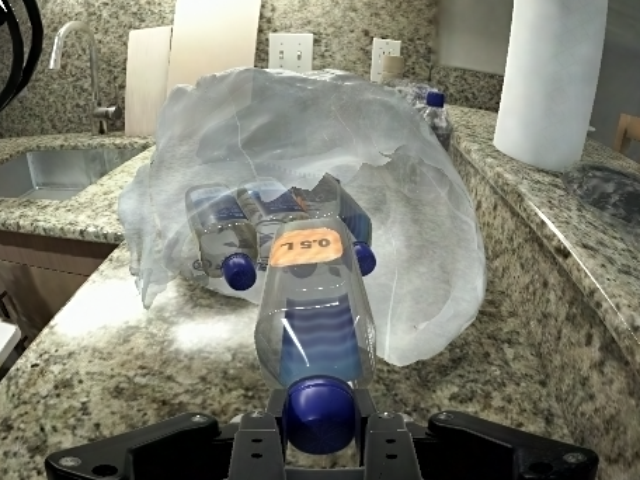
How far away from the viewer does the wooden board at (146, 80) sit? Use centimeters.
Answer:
Somewhere near 89.5 cm.
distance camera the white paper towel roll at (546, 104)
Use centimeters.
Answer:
Roughly 39.8 cm.
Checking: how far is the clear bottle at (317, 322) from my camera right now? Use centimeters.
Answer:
That's 16.9 cm.
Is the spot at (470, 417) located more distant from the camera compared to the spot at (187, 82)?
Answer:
No
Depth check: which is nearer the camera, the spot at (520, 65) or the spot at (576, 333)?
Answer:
I'd say the spot at (576, 333).
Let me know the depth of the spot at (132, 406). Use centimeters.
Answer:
It's about 23.7 cm away.
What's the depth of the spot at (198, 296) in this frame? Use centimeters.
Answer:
Looks like 36.0 cm.
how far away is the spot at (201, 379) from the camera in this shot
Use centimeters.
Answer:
27.0 cm or so.
